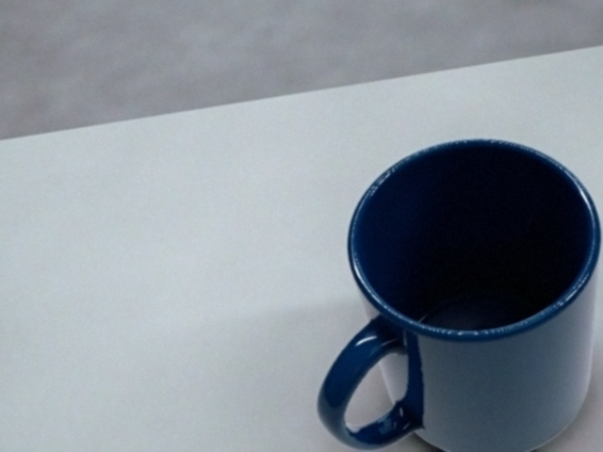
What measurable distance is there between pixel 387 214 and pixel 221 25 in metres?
1.449

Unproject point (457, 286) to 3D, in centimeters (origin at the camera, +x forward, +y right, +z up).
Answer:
(38.0, 6.6, -2.6)

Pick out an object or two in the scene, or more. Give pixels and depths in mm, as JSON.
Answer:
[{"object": "desk mug", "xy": [468, 370], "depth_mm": 282}]

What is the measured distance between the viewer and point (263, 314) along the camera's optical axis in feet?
1.328

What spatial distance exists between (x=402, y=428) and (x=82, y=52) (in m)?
1.553

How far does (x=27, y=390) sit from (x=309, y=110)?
7.88 inches

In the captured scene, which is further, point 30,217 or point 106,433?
point 30,217

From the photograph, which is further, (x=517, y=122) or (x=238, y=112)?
(x=238, y=112)

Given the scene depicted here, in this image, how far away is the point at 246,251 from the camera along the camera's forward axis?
1.406 feet

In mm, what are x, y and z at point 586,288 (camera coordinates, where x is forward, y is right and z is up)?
(273, 87, -19)

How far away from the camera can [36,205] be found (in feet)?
1.568

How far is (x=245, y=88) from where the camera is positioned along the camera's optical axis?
1.590m

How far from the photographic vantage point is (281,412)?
1.225 feet

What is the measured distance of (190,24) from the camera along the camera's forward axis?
1.734 meters

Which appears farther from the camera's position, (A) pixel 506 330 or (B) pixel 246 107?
(B) pixel 246 107

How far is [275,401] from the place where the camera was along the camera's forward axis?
1.237ft

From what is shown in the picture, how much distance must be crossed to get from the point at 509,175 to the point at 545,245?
36mm

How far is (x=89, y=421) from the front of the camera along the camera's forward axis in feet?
1.282
